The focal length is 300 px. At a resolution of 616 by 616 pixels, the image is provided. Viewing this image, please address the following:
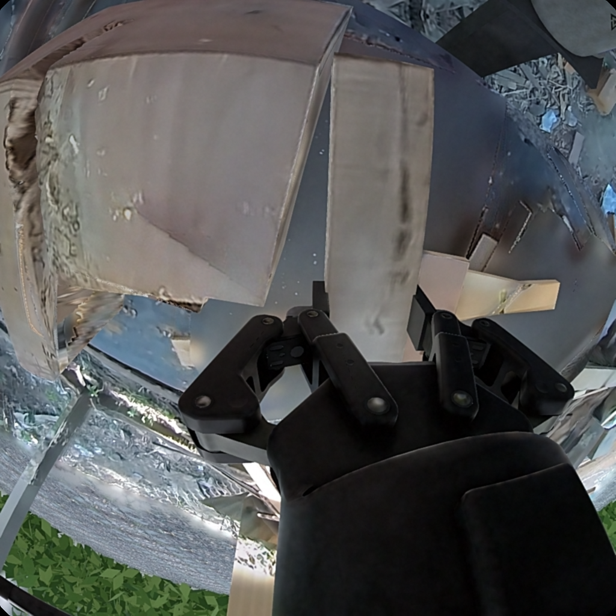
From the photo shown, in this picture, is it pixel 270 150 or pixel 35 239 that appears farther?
pixel 35 239

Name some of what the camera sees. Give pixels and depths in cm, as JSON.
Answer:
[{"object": "yellow board", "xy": [499, 293], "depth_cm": 35.9}, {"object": "grey weathered plank", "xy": [369, 230], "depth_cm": 13.4}]

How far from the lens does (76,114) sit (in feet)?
0.441

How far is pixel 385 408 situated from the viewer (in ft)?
0.237

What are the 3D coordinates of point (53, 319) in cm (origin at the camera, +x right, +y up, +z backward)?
(-25.5, -1.1, -21.9)

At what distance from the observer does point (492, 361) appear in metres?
0.117

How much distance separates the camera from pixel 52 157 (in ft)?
0.484

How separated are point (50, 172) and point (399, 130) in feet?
0.821

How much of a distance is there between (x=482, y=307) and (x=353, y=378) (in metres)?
0.372

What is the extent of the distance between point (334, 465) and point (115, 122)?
0.744ft

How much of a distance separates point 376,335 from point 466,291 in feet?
0.877

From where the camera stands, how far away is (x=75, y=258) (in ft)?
0.619

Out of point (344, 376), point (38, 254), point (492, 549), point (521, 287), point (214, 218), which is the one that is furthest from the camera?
point (521, 287)

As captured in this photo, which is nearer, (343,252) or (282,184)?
(343,252)

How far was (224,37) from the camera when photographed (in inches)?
5.27

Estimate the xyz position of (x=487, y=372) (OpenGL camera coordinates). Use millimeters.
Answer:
(86, -31, -121)

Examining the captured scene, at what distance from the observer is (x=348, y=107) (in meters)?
0.107

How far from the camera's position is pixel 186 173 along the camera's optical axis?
0.163 meters
